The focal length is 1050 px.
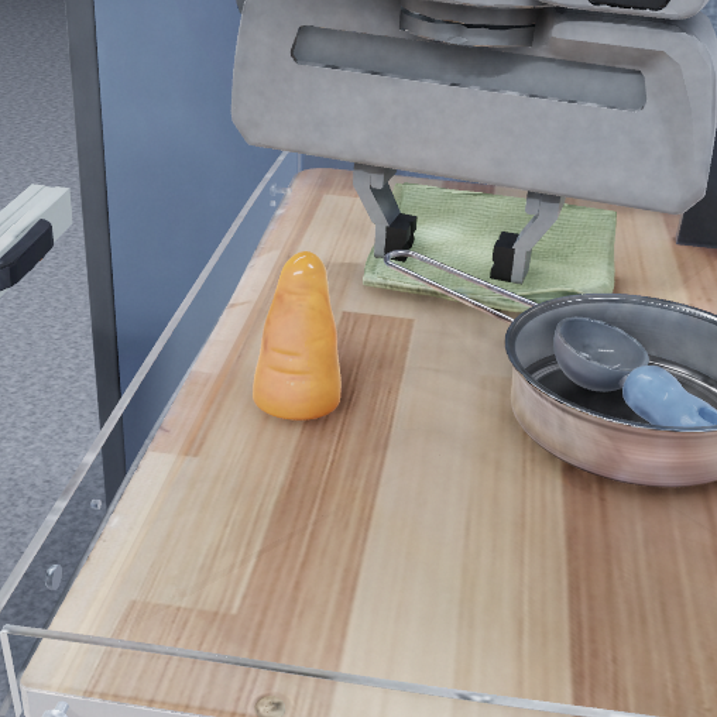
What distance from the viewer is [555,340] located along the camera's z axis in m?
0.390

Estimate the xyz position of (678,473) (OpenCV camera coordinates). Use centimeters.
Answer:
(10.4, 3.8, 34.1)

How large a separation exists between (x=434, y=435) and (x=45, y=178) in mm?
1988

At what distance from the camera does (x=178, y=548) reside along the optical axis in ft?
1.014

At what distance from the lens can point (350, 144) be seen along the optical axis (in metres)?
0.440

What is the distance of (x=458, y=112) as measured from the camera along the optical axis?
1.375 ft

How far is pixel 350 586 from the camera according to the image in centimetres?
29.9

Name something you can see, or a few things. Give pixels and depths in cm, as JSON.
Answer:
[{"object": "silver metal pan", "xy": [675, 459], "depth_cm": 33.7}]

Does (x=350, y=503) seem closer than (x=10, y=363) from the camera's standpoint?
Yes

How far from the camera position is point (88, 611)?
28.5 cm

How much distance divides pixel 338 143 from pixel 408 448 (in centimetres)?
14.8

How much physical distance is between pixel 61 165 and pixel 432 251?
6.381 feet

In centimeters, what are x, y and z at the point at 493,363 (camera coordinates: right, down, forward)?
(5.3, 0.2, 41.5)

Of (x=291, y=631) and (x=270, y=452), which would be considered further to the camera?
(x=270, y=452)

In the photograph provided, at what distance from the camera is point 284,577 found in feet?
0.986

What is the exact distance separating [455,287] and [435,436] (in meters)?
0.107

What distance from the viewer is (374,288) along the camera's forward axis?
467 millimetres

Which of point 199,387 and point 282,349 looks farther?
point 199,387
